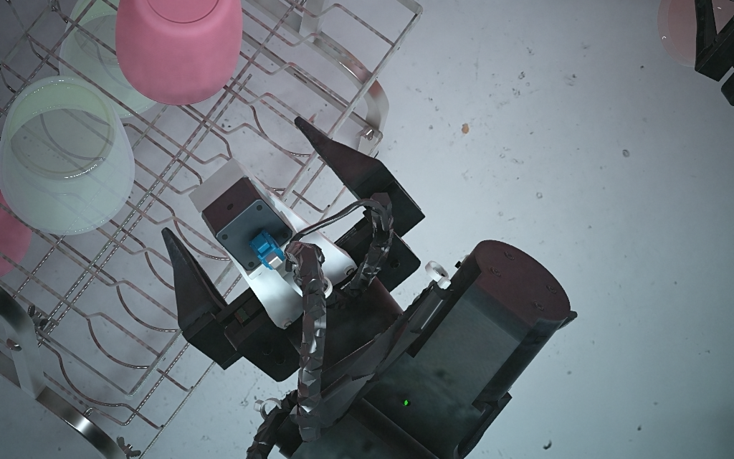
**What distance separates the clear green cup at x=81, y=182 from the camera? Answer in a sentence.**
I'd estimate 3.9 feet.

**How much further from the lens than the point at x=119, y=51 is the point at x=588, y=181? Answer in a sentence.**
I'd say 1.1 feet.

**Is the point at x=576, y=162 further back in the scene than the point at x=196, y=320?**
yes

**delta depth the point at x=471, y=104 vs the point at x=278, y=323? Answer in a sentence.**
The gap is 1.7 feet.

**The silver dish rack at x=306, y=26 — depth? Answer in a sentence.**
The camera is 4.6 feet from the silver dish rack at x=306, y=26.

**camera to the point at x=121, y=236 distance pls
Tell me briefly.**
5.0 feet from the camera.

